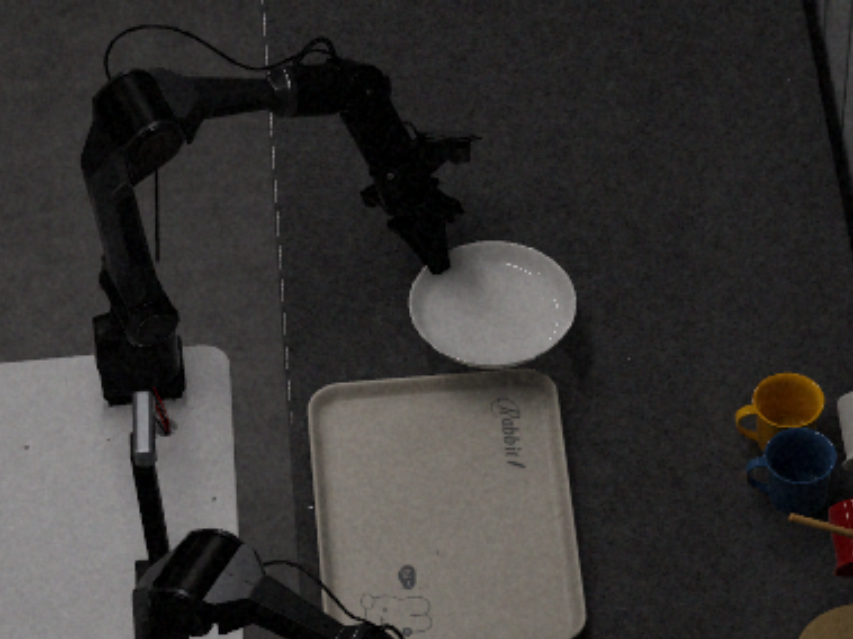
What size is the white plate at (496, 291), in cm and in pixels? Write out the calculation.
Real span ~ 18.2 cm
Edges: (409, 304), (575, 304)
Apparent span = 575 - 409 = 166 px
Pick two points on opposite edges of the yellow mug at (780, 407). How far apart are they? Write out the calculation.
Real span ~ 9.8 cm
Edges: (736, 427), (820, 390)
Apparent span = sqrt((820 - 736)**2 + (427 - 390)**2) = 92 px
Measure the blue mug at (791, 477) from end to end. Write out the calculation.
Real span ~ 9.2 cm
Edges: (770, 501), (828, 437)
Apparent span = sqrt((828 - 770)**2 + (501 - 437)**2) = 86 px
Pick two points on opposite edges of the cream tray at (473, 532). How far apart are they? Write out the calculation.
Real span ~ 27.2 cm
Edges: (317, 525), (571, 504)
Apparent span = sqrt((571 - 317)**2 + (525 - 504)**2) = 255 px
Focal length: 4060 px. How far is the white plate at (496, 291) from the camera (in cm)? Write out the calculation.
Depth = focal length * real span / apparent span = 4060 * 18.2 / 166 = 445.1 cm
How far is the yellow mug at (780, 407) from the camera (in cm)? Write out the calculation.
Depth = focal length * real span / apparent span = 4060 * 9.8 / 92 = 432.5 cm
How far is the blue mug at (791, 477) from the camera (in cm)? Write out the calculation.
Depth = focal length * real span / apparent span = 4060 * 9.2 / 86 = 434.3 cm
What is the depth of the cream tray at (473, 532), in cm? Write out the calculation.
Depth = focal length * real span / apparent span = 4060 * 27.2 / 255 = 433.1 cm
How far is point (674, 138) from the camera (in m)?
4.680
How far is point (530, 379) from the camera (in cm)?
446.1
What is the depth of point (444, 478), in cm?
439.4
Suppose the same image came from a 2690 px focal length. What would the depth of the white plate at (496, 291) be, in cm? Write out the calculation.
Depth = focal length * real span / apparent span = 2690 * 18.2 / 166 = 294.9 cm
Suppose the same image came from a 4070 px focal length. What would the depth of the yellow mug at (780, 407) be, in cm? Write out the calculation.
Depth = focal length * real span / apparent span = 4070 * 9.8 / 92 = 433.5 cm
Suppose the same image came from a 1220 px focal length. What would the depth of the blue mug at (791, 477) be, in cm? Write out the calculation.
Depth = focal length * real span / apparent span = 1220 * 9.2 / 86 = 130.5 cm
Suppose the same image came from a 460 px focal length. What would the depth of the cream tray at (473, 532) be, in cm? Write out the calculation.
Depth = focal length * real span / apparent span = 460 * 27.2 / 255 = 49.1 cm
